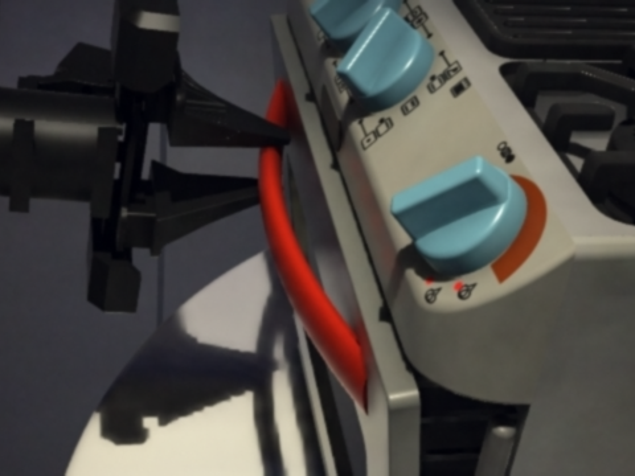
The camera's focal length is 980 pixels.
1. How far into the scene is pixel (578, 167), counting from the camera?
41.0 cm
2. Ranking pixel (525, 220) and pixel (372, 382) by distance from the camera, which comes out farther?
Pixel (372, 382)
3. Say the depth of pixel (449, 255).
32.4 cm
